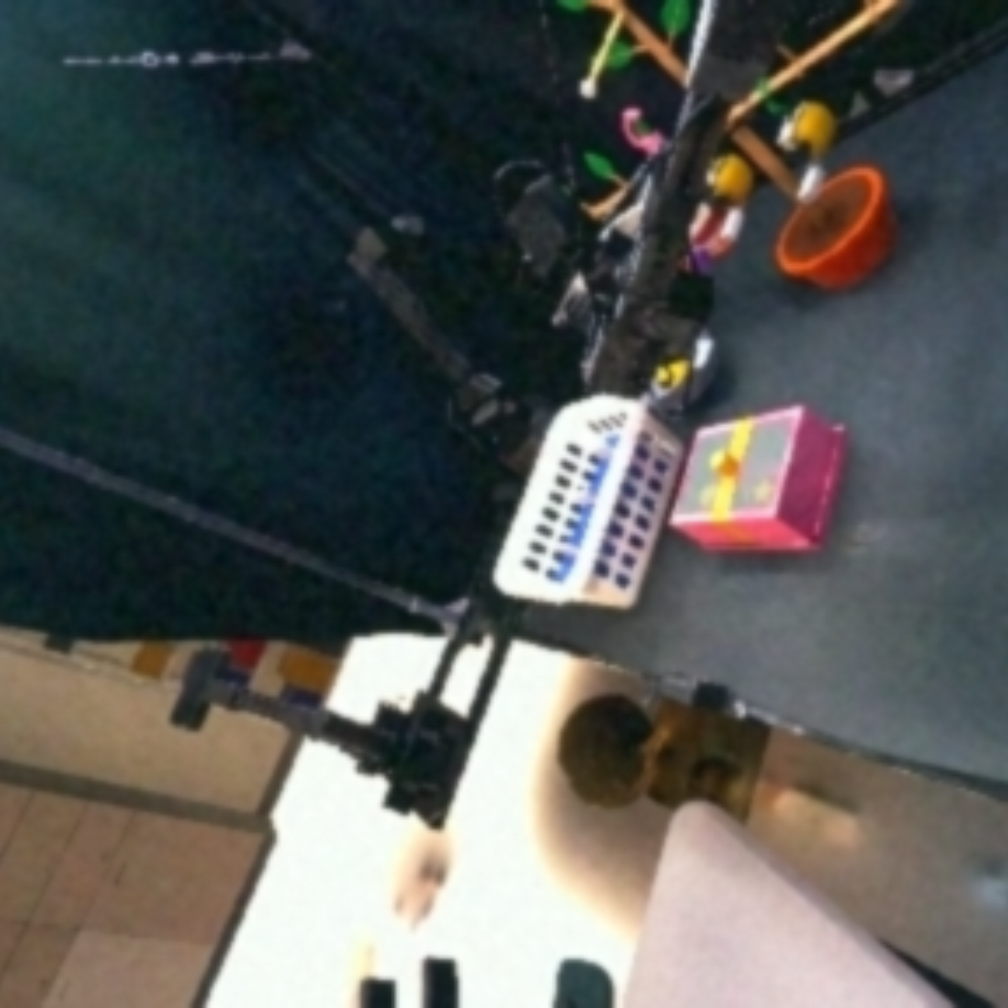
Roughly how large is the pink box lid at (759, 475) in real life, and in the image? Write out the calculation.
Real span ≈ 14.5 cm
Endpoints: (690, 458), (825, 492)
Span in pixels = √((825 − 690)² + (492 − 458)²) = 139 px
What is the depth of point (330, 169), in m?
1.059
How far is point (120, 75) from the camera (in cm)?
92.5
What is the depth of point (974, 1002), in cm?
63.4
